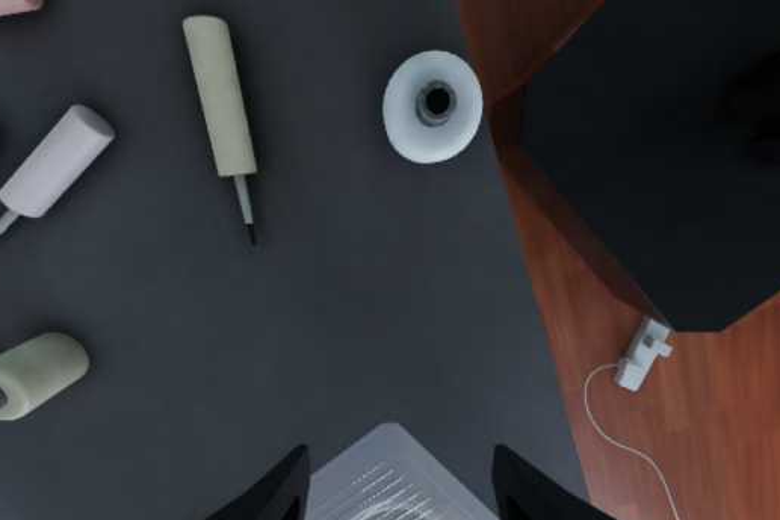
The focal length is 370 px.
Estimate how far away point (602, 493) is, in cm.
118.3
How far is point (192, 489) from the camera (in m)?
0.233
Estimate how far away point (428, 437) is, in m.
0.216
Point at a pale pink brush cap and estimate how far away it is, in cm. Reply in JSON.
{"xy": [55, 171], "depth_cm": 15.5}
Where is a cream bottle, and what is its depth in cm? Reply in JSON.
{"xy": [12, 393], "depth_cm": 16.5}
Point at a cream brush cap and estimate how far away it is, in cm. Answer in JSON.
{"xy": [216, 91], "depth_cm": 14.2}
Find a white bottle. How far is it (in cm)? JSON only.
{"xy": [428, 121], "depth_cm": 11.9}
